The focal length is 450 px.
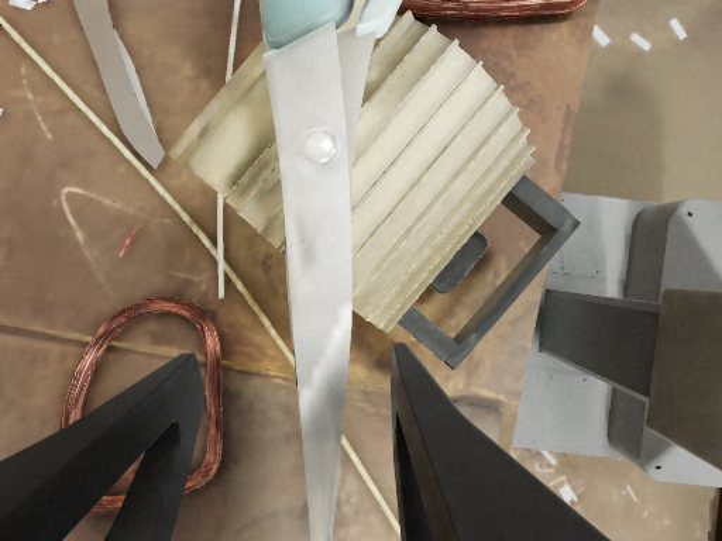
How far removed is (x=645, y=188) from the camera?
1.106 meters

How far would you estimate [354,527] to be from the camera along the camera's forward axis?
306mm

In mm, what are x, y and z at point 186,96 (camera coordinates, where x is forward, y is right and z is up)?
(300, -117, 117)

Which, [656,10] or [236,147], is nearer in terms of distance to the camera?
[236,147]

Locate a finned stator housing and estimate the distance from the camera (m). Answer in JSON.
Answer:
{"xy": [416, 203], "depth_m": 0.195}

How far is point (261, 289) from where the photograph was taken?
11.91 inches

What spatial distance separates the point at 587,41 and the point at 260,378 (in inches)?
12.48

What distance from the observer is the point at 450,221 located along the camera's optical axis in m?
0.203

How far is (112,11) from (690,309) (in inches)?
22.55

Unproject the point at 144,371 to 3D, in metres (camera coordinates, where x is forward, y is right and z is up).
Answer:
(0.303, -0.147, -0.068)

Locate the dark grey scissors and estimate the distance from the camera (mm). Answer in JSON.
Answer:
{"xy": [131, 120], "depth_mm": 294}

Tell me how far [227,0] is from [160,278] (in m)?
0.192

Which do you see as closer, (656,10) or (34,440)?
(34,440)

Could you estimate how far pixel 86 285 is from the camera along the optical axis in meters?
0.302

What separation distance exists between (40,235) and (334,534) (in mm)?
285

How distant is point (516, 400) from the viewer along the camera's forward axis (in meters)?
0.305

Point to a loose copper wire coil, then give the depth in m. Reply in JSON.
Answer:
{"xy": [193, 309], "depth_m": 0.293}

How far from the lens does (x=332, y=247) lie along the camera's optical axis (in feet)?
0.419

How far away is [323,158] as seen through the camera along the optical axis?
0.126 m

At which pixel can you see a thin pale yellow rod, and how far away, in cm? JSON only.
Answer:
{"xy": [168, 197], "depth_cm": 29.6}
